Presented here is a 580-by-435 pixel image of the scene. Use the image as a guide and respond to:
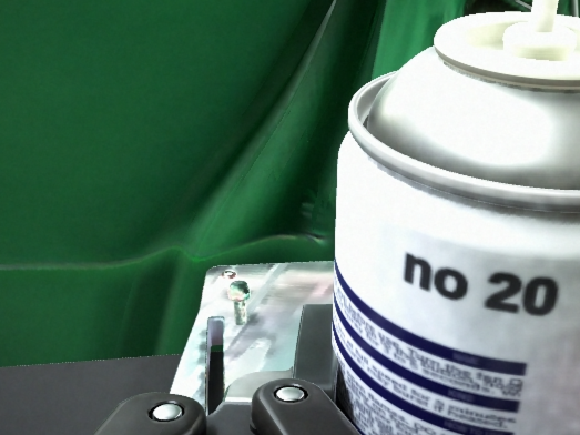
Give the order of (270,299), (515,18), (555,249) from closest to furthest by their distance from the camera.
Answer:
(555,249) < (515,18) < (270,299)

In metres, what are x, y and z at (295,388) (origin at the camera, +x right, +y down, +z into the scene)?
(0.001, 0.027, 0.120)

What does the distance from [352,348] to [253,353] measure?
0.321 m

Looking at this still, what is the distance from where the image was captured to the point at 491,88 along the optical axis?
106 mm

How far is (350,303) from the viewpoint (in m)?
0.126

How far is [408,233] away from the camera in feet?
0.354

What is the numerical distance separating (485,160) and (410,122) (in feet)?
0.044

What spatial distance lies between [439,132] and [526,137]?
0.039 ft

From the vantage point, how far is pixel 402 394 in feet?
0.396

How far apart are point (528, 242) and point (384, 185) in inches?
0.88

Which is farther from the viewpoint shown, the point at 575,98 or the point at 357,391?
the point at 357,391

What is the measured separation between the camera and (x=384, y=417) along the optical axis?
12.6 centimetres

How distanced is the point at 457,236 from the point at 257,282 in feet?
1.354

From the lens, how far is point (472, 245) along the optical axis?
4.03 inches

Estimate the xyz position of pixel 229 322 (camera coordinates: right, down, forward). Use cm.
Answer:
(-3.7, 6.4, 47.1)

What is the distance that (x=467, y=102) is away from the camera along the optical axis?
106mm

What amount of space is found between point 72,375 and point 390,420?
0.372m

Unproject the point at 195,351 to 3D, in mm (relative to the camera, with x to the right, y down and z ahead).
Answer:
(-54, 77, 446)

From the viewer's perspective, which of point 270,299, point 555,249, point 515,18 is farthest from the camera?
point 270,299

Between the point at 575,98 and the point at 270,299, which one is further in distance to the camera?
the point at 270,299

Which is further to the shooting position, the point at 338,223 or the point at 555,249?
the point at 338,223

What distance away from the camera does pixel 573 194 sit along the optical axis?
97 millimetres

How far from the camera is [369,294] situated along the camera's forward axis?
11.9 cm
